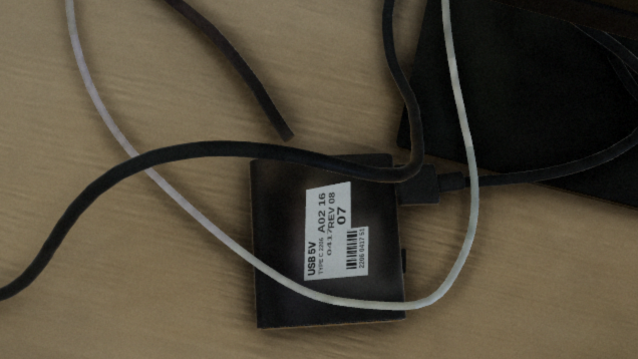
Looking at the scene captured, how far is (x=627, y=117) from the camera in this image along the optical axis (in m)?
0.479

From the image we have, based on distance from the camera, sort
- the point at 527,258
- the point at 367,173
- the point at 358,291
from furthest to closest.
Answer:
the point at 527,258
the point at 358,291
the point at 367,173

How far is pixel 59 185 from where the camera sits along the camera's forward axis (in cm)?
45.5

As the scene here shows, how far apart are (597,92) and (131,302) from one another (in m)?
0.258

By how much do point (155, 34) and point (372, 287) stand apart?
170 millimetres

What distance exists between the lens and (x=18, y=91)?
46.4cm

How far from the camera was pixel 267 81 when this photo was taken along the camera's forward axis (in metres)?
0.476

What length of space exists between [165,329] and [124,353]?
2.1 centimetres

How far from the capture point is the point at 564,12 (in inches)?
13.83

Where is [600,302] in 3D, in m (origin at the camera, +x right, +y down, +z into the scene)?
(0.141, 0.062, 0.466)

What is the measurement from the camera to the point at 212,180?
46.2 centimetres

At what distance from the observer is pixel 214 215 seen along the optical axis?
459 mm

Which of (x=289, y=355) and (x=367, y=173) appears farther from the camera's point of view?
(x=289, y=355)

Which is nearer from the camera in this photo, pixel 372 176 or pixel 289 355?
pixel 372 176

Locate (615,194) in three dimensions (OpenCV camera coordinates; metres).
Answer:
(0.151, 0.007, 0.471)

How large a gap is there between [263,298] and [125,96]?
0.124m

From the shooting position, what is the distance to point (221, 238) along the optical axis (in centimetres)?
43.7

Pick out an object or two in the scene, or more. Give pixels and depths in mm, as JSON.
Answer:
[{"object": "black cable", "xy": [205, 148], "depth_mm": 321}]
